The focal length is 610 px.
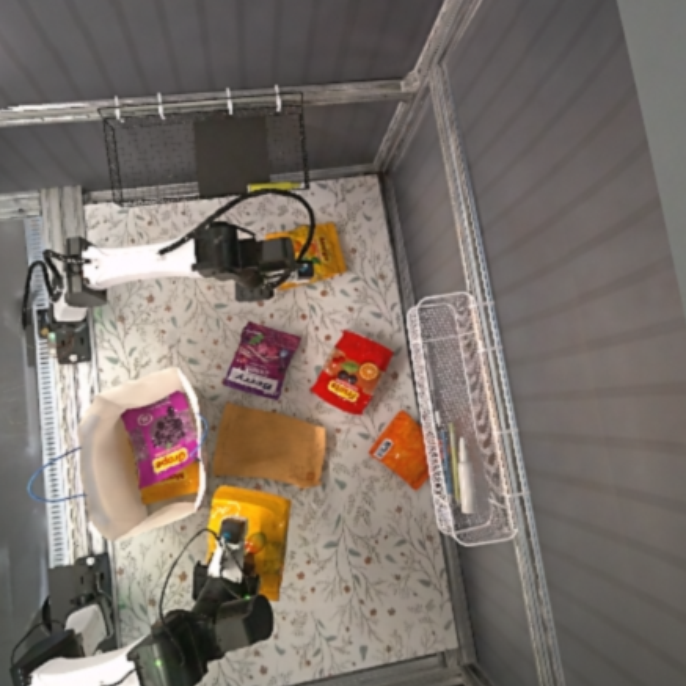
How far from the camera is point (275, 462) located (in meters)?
1.356

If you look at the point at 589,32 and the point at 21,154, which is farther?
the point at 21,154

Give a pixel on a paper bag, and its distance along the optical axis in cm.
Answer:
[102,430], 117.9 cm

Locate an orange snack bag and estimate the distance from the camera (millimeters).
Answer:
(405, 438), 1394 millimeters

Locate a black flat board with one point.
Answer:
(228,153)

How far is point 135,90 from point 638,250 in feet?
2.821

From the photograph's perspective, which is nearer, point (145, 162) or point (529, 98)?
point (529, 98)

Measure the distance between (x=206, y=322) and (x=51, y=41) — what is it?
677 mm

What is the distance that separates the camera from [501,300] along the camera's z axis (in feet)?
3.224

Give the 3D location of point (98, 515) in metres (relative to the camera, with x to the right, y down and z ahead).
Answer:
(-0.420, 0.294, 1.065)

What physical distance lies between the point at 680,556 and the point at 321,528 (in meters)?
0.877

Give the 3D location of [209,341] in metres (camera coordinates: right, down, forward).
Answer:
(-0.306, -0.005, 1.400)

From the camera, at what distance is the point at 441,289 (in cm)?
130.0

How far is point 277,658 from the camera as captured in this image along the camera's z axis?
1.339 m

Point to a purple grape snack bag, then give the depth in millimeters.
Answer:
(160,456), 1240 millimeters

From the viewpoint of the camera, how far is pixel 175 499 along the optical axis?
1341 millimetres

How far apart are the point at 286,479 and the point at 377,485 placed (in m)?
0.211

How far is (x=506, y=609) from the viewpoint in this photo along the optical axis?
118.6cm

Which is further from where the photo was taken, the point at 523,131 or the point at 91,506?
the point at 91,506

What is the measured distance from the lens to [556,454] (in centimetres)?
87.0

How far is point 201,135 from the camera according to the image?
1143 millimetres

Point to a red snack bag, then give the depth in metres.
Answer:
[352,371], 1.373 metres
